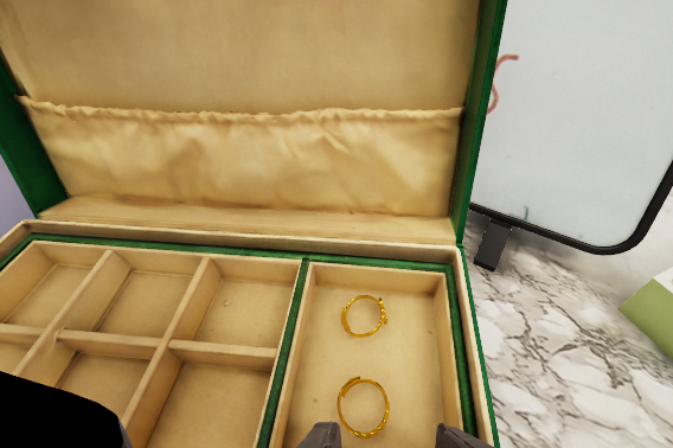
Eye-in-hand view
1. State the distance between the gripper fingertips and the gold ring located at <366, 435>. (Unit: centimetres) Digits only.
2.3
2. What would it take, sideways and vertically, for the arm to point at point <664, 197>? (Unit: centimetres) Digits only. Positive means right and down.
(15.5, -4.6)
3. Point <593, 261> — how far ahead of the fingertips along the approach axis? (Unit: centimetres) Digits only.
11.3
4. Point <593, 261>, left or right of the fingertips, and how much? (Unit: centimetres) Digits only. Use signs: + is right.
14.7
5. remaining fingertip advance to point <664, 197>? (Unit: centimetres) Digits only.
8.5
